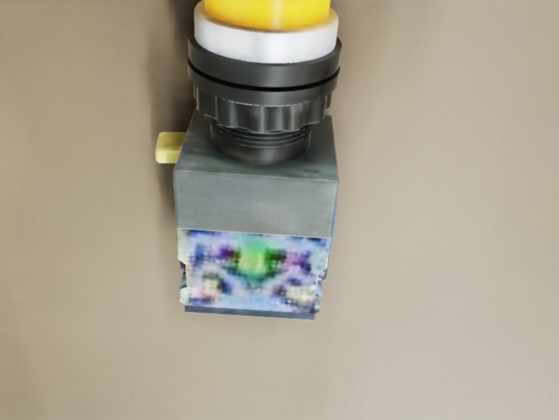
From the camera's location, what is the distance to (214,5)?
9.4cm

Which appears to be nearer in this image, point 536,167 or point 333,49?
point 333,49

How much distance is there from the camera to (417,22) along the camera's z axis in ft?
0.394

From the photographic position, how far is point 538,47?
12.2 cm

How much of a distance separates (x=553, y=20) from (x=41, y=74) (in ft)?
0.378

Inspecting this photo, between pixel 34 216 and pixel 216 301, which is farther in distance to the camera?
pixel 34 216

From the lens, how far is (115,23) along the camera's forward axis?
0.122 meters

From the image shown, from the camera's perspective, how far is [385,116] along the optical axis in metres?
0.131

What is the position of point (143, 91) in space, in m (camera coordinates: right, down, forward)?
(-0.032, -0.028, 0.130)

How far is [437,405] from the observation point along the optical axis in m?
0.184

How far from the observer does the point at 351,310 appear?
16.3cm

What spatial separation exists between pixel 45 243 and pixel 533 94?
0.131 meters

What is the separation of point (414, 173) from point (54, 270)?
0.103 meters

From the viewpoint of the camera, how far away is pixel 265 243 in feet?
0.378

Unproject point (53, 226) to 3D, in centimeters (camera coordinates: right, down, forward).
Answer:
(-6.1, 0.4, 15.0)

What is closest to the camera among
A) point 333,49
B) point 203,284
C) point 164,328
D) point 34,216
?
point 333,49

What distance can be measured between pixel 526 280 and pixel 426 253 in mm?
31

